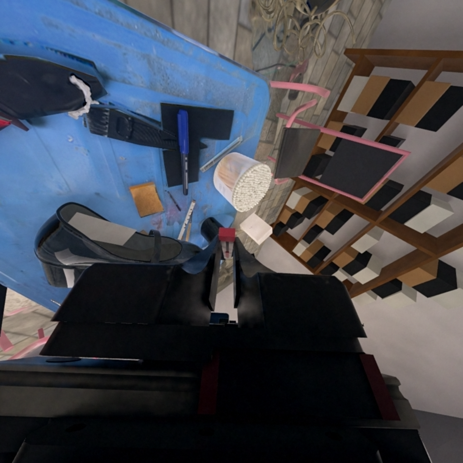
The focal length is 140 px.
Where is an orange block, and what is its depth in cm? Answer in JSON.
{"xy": [142, 200], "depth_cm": 22.5}
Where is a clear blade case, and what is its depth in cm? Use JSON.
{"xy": [236, 141], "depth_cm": 26.9}
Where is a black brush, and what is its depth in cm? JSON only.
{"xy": [137, 127], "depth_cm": 16.8}
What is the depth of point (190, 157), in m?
0.236
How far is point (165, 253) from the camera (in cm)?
30.5
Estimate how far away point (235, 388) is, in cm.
2.3
